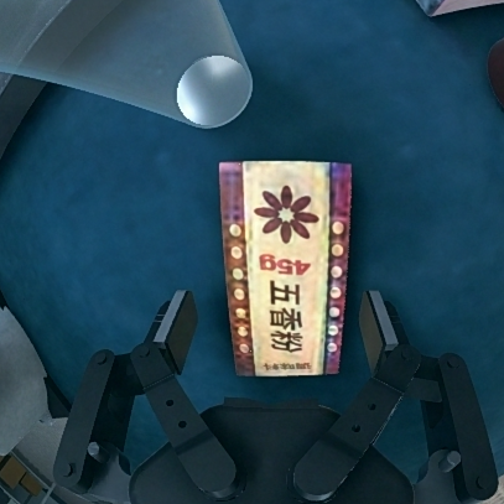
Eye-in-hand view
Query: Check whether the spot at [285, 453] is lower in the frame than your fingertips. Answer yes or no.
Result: Yes.
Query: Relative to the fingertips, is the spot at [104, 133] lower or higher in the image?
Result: Higher.
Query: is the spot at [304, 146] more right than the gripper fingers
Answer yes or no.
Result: Yes.
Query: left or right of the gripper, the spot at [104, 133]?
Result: Left.
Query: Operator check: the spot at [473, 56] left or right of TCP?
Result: Right.
